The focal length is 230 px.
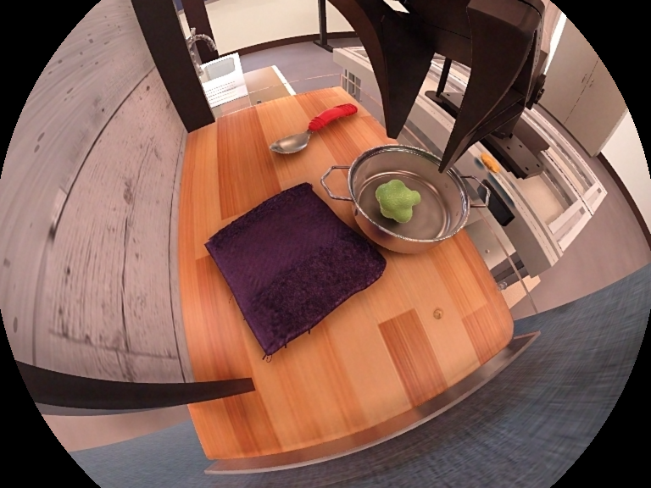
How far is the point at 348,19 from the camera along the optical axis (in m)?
0.077

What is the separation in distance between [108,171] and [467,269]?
0.887ft

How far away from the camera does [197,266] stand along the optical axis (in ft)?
0.555

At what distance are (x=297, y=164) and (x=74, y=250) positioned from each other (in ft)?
0.647

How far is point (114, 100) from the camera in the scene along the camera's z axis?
96 mm

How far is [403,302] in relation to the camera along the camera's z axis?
15.1cm

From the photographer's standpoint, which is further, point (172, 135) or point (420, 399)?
point (172, 135)

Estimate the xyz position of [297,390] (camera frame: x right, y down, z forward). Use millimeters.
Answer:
(-18, 95, 126)

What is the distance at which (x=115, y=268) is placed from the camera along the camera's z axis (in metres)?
0.091

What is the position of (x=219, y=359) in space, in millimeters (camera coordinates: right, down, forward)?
(-75, 82, 135)

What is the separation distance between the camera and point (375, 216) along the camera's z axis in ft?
0.597

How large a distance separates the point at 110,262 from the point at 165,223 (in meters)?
0.085

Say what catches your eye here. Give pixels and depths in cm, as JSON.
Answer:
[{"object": "spoon", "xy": [285, 145], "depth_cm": 22.6}, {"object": "purple cloth", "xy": [302, 238], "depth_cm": 16.4}, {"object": "silver metal pot", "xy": [403, 161], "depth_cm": 19.3}, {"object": "green vegetable", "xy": [394, 199], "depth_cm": 15.7}]

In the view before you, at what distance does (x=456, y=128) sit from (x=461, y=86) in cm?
45.9

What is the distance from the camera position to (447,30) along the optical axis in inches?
2.62

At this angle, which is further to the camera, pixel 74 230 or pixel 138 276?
pixel 138 276

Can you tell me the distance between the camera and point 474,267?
15.9 centimetres

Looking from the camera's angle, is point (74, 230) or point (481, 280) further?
point (481, 280)
